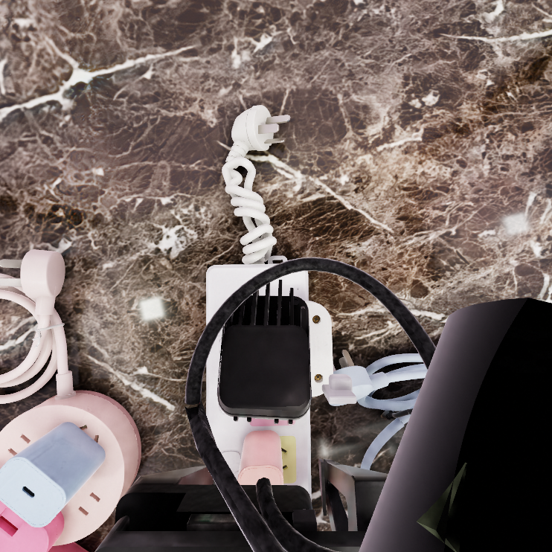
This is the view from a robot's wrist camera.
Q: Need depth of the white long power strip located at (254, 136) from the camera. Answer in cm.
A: about 22.2 cm
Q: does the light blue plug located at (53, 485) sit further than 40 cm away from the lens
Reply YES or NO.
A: NO
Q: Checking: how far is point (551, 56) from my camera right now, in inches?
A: about 10.2 in
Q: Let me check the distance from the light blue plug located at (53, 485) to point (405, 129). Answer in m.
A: about 0.364 m
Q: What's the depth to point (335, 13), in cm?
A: about 25.4 cm
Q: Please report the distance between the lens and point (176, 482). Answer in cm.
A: about 11.2 cm
